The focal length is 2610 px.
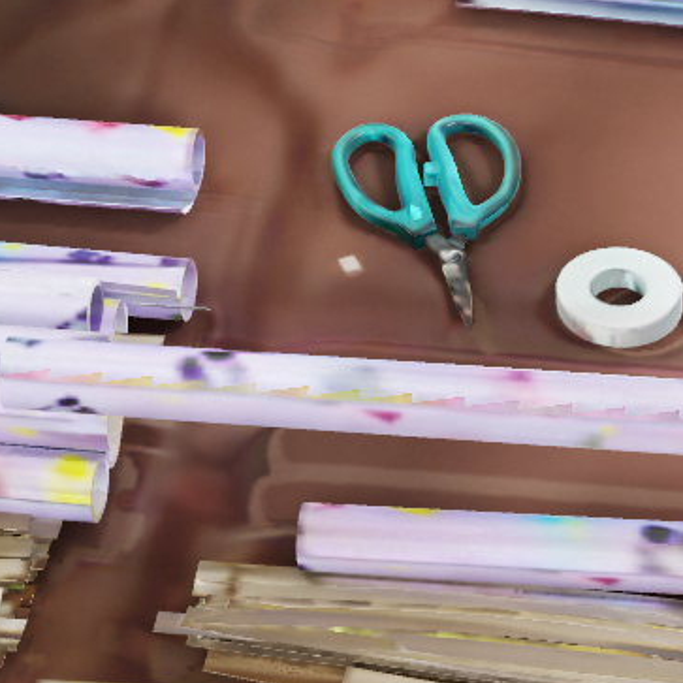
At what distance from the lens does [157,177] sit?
47.65 inches

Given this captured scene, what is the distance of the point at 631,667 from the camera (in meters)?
0.983

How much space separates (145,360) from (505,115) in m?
0.342

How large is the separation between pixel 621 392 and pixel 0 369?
0.232 metres

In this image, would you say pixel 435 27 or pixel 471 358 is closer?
pixel 471 358

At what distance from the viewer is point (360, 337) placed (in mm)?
1144

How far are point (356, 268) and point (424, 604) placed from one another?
0.216 m

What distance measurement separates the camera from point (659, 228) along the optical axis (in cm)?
119.3

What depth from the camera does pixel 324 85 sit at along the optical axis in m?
1.294

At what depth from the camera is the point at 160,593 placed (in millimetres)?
1038

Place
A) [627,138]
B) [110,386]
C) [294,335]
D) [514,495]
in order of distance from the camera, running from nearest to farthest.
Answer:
1. [110,386]
2. [514,495]
3. [294,335]
4. [627,138]

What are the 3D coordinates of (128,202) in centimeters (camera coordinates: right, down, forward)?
(-9.9, -6.5, 121.6)

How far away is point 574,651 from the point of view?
0.990 m

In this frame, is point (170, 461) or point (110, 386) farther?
point (170, 461)

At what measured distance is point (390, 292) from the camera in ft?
3.826

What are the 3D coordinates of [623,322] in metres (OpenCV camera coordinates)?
(0.122, -0.008, 1.128)

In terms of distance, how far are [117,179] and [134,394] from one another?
258 mm
